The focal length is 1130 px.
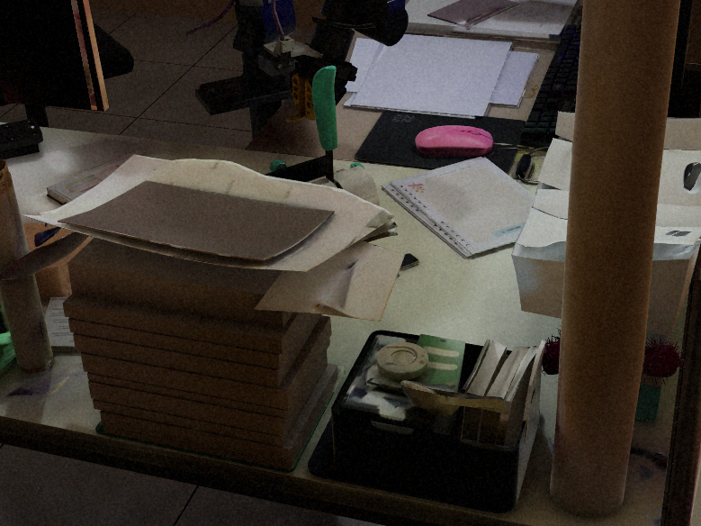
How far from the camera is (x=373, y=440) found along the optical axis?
105.8 centimetres

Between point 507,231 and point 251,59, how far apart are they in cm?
55.8

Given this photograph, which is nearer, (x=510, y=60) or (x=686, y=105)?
(x=686, y=105)

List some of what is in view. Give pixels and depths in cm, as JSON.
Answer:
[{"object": "brown cardboard sheet", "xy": [148, 204], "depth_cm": 114.9}]

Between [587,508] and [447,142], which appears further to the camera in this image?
[447,142]

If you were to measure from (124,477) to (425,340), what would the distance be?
120.4 cm

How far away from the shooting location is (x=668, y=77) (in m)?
0.827

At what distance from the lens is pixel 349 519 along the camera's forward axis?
2063 millimetres

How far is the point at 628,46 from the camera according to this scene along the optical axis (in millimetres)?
801

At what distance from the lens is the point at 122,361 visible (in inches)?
43.74

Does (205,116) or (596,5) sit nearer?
(596,5)

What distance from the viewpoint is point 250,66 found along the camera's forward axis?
1.787 metres

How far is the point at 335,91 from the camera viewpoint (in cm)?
164.5

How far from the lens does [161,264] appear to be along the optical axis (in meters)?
1.093

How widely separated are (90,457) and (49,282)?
23.8cm

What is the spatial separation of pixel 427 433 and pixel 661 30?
42.4cm

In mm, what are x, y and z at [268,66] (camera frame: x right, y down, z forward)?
(-116, -278, 1596)

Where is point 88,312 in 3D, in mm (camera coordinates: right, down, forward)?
(-254, 48, 1100)
